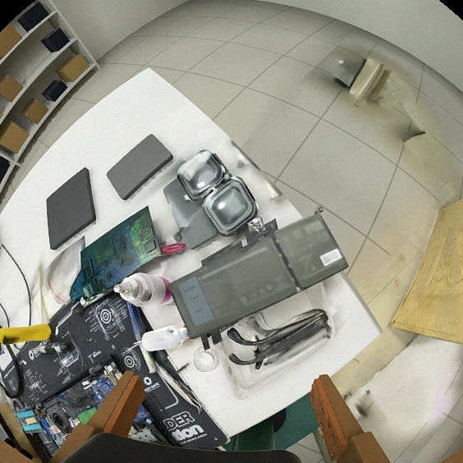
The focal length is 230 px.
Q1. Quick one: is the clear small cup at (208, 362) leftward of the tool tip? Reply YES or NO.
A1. YES

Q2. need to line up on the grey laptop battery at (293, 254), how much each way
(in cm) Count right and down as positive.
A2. 7.0, -2.2

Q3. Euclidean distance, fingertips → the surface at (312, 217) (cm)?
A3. 22.9

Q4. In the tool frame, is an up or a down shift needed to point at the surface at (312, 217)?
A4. up

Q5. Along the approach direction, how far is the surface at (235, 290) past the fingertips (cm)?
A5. 17.7

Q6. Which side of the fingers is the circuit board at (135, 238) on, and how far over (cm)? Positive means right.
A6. -14.6

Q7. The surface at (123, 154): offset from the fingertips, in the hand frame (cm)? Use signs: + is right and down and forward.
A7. -21.7, -19.1, 34.1

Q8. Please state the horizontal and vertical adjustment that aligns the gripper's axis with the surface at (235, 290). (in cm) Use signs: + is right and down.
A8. 0.3, 1.9

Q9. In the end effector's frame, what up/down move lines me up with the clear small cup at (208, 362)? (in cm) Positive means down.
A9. 13.8

